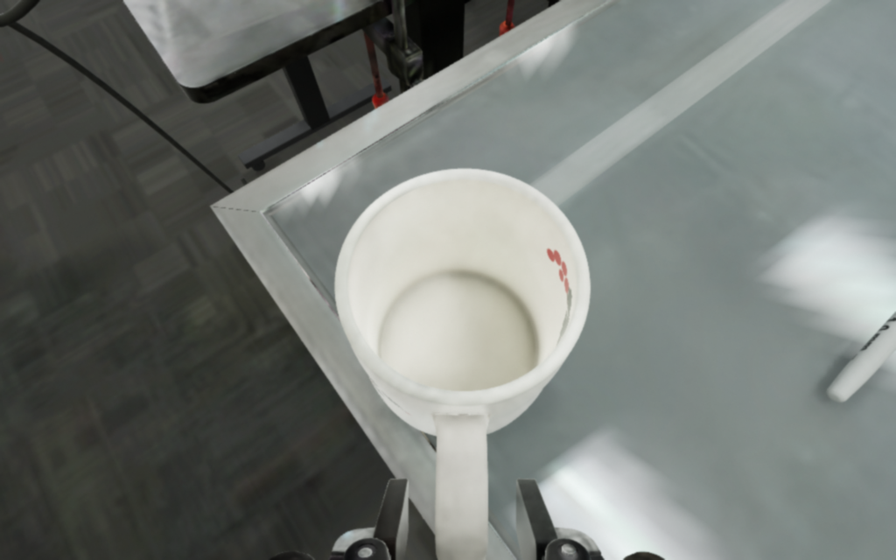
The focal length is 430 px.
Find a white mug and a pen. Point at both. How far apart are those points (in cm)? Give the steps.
White mug: pixel (434, 280), depth ≈ 25.2 cm
Pen: pixel (882, 342), depth ≈ 23.4 cm
Difference in the image plane ≈ 24.8 cm
Depth difference = 25.2 - 23.4 = 1.8 cm
Total distance = √(difference in the image plane² + depth difference²) = √(24.8² + 1.8²) = 24.9 cm
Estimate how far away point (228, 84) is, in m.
0.353
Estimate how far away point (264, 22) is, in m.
0.371
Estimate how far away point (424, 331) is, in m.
0.241
